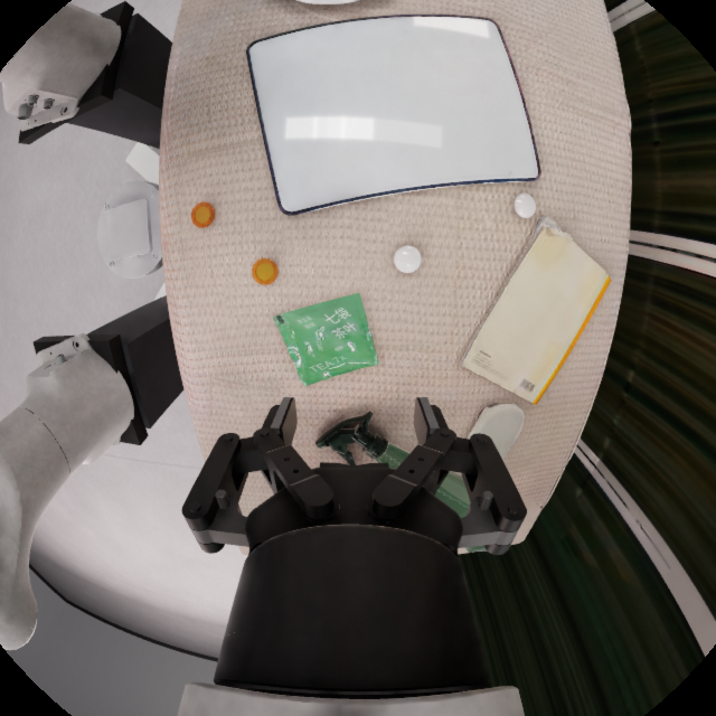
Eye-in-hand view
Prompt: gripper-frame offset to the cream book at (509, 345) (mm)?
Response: 189 millimeters right, then 15 millimeters down, then 165 millimeters forward.

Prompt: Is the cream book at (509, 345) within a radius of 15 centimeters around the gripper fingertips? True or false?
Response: False.

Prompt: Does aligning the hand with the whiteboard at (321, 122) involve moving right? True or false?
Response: False.

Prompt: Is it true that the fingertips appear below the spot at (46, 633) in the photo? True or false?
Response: False.

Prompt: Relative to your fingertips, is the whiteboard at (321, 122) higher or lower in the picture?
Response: Higher.

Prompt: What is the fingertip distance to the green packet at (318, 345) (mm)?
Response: 164 millimeters.

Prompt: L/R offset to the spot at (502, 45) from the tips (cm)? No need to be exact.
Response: 17 centimeters right.

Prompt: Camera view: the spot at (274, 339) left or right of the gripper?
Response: Left.

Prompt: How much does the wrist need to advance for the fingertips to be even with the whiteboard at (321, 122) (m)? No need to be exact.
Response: 0.16 meters.

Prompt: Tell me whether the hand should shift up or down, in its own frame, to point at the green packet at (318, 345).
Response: Down.

